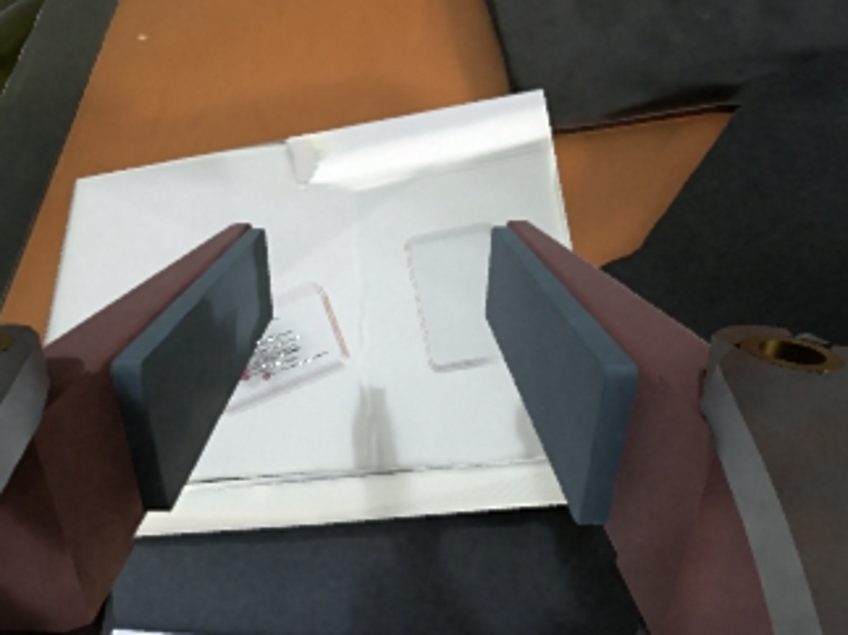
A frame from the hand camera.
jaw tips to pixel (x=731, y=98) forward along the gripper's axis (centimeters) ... 18.6
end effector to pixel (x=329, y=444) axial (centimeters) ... 4.0
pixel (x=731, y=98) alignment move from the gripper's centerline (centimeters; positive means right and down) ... +17.0, -3.2
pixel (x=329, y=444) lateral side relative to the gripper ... left
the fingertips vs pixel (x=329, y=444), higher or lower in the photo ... higher
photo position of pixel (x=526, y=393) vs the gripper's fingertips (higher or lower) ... lower
